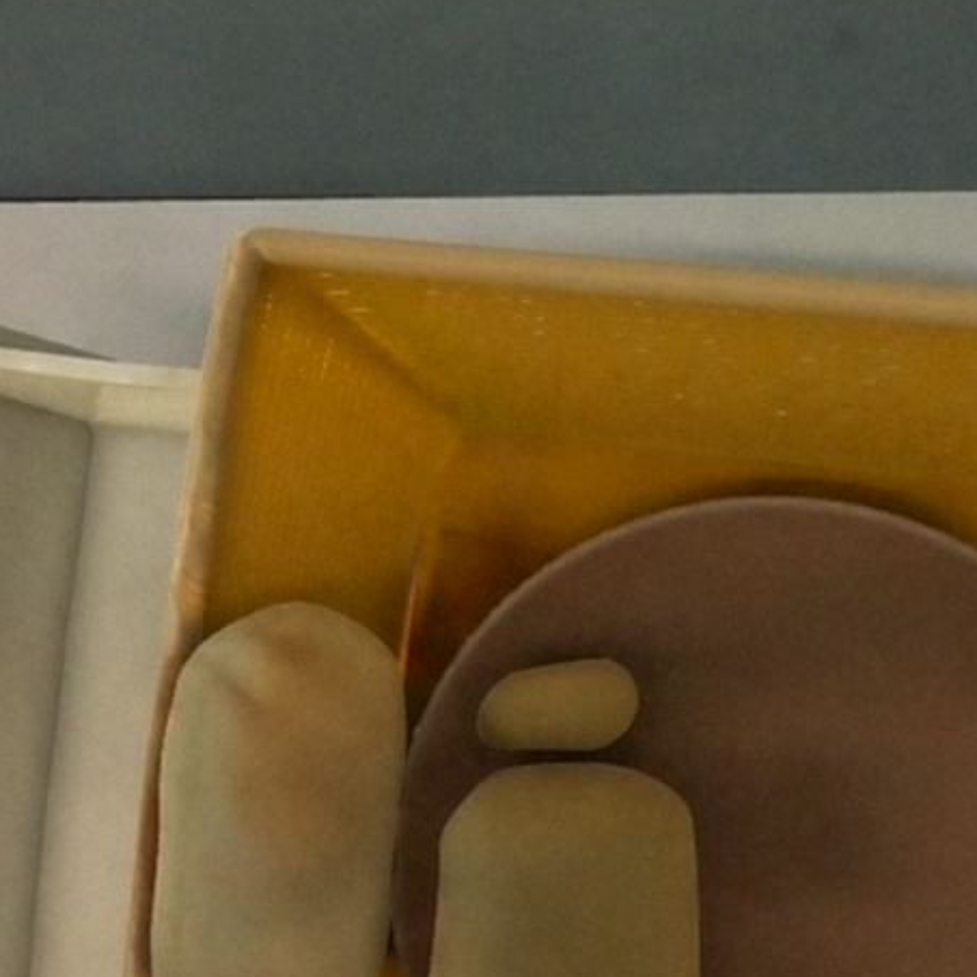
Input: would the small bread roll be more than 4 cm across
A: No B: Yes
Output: A
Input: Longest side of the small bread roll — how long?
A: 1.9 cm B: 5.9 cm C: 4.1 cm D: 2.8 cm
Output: C
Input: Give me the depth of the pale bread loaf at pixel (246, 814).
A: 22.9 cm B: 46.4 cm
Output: A
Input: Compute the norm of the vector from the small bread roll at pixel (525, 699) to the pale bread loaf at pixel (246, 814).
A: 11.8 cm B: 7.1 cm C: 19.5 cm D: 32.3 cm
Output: B
